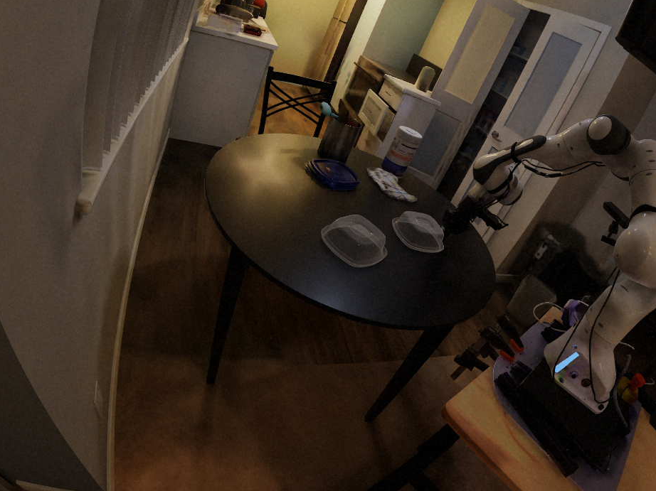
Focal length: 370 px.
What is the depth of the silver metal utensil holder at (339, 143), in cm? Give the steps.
Actual span ≈ 12.4 cm
Edge pixels: (324, 133), (353, 144)
Span in pixels = sqrt((353 - 324)^2 + (144 - 133)^2) = 31 px
Distance from the camera = focal length * actual span / span in pixels = 370 * 12.4 / 31 = 148.0 cm
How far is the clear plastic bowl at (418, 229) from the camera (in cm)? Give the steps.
Actual span ≈ 16.8 cm
Edge pixels: (393, 227), (443, 236)
Span in pixels = sqrt((443 - 393)^2 + (236 - 227)^2) = 51 px
Distance from the camera = focal length * actual span / span in pixels = 370 * 16.8 / 51 = 121.9 cm
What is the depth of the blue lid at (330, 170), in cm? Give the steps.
Actual span ≈ 18.2 cm
Edge pixels: (311, 166), (358, 177)
Span in pixels = sqrt((358 - 311)^2 + (177 - 166)^2) = 48 px
Distance from the camera = focal length * actual span / span in pixels = 370 * 18.2 / 48 = 140.3 cm
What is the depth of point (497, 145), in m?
2.790
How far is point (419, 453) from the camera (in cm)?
123.4
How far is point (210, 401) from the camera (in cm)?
120.9
